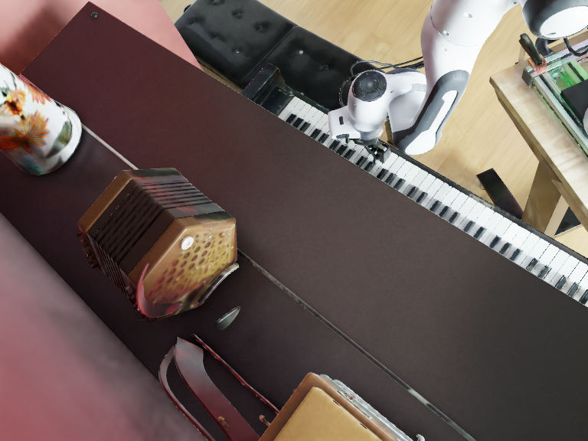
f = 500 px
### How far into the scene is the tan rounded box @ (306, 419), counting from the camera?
Approx. 0.405 meters

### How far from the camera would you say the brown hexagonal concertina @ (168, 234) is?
Approx. 0.587 meters

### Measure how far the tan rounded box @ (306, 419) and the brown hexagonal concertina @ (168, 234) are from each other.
Approx. 0.281 meters

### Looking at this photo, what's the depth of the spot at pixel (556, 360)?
Approx. 0.580 meters

